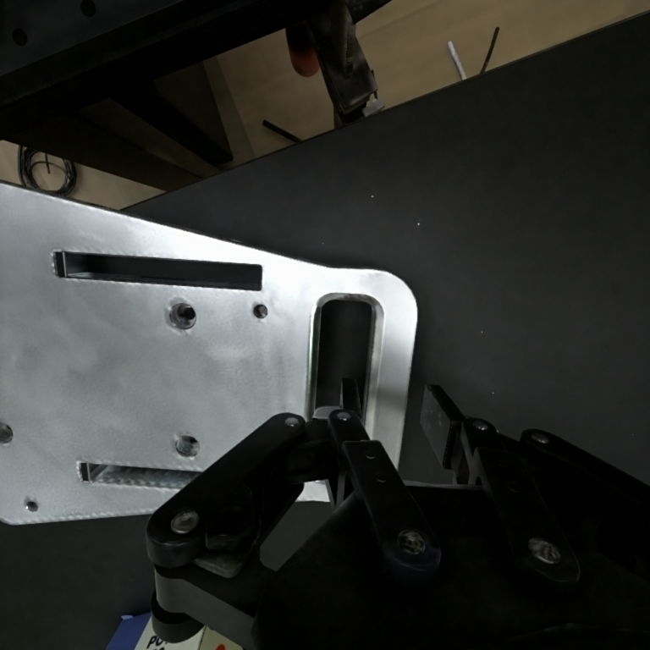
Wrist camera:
- How far back from the lens is the surface at (491, 511)? Answer in cm.
- 8.1 cm
- Checking: how far is the surface at (554, 326) from the surface at (491, 511)? Answer in cm.
- 13.4 cm
- Of the surface at (554, 326) and the surface at (94, 161), which has the smaller depth?
- the surface at (554, 326)
- What's nearer the camera in this picture, the surface at (197, 591) or the surface at (230, 298)?
- the surface at (197, 591)
- Tell me the distance between the surface at (550, 203) and the surface at (197, 591). Answer in cm.
- 20.1 cm
- What's the depth to the surface at (550, 203)? Answer in cm.
- 16.3 cm
- Compute the depth of the surface at (371, 403) in camera coordinates. Answer in cm.
- 16.8 cm
- Distance, the surface at (94, 161) to the surface at (230, 298)? Answer in cm.
- 34.8 cm
